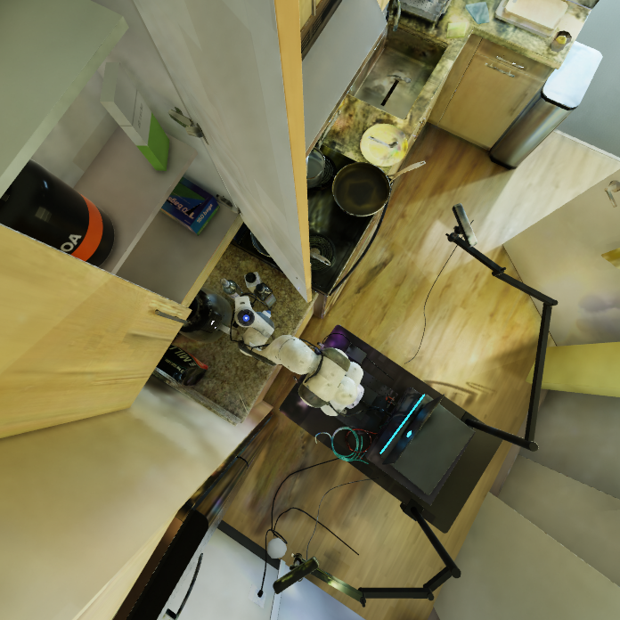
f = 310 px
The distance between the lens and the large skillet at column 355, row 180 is 1.79 m.
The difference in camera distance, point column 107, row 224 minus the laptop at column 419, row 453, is -0.85 m.
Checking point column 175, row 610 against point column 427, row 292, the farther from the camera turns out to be point column 427, row 292.
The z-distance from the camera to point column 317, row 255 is 1.65 m.
